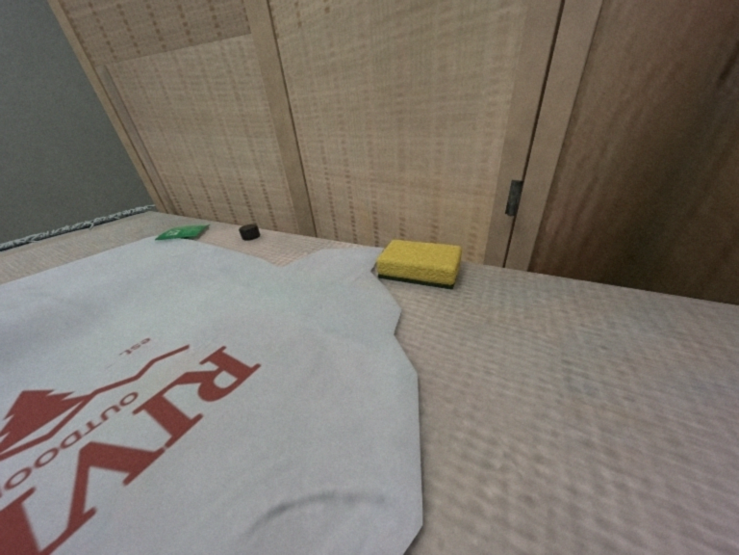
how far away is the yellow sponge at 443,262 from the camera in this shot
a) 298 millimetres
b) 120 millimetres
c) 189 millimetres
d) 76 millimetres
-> a
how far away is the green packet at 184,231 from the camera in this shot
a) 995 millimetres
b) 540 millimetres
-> b
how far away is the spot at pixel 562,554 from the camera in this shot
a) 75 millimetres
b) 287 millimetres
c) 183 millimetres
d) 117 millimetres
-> d
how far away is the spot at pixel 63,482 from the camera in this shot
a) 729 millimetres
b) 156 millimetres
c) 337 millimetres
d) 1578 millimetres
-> b
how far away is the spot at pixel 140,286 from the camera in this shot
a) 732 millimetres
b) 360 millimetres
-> b
